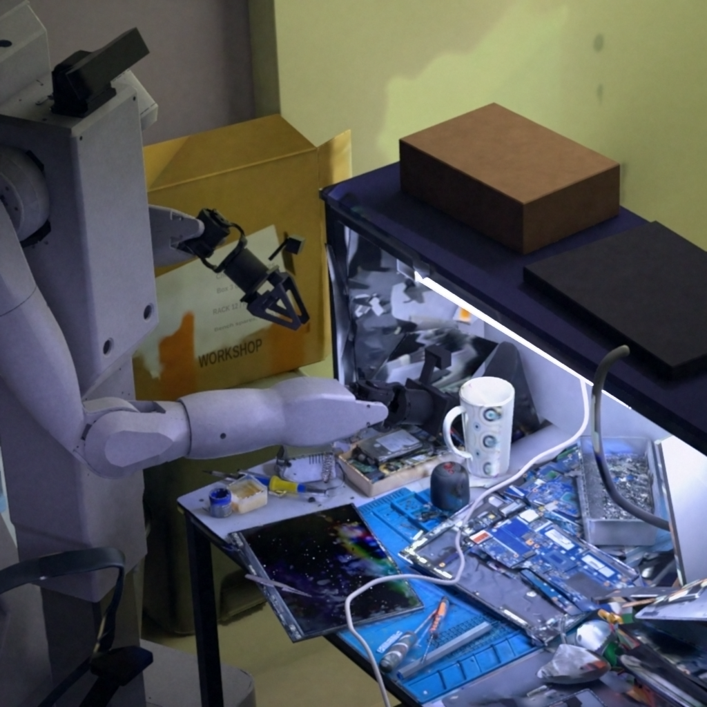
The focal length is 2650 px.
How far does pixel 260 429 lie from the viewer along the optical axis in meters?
4.160

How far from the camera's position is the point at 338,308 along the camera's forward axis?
4327mm

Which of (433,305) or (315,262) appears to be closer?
(433,305)

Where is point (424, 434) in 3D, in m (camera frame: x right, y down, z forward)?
(0.118, 0.136, 4.429)

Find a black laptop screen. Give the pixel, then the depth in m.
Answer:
(335, 554), 4.163 m

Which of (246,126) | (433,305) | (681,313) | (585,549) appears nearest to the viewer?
(681,313)

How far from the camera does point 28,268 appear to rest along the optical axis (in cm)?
398.0

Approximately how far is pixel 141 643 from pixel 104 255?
1059 mm

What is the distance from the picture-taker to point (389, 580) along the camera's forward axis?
4098 millimetres

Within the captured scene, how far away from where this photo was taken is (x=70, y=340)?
4.128m

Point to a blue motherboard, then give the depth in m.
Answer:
(535, 538), 4.121 m

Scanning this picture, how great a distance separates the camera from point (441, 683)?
3887 mm

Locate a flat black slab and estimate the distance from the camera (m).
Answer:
[625, 301], 3.841 m

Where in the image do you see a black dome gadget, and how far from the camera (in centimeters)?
(456, 480), 424.0 centimeters

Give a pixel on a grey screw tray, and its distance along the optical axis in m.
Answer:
[640,528], 4.092 m

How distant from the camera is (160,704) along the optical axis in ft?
15.489

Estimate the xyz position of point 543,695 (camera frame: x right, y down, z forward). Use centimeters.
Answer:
(27.6, 49.8, 385.3)

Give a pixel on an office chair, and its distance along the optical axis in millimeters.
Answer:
(103, 661), 4274 millimeters

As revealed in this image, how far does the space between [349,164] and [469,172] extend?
1.060 metres

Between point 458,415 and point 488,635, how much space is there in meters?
0.527

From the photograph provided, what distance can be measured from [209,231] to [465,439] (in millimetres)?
539

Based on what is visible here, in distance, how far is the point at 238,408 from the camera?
4148 millimetres

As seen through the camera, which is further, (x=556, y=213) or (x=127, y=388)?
(x=127, y=388)
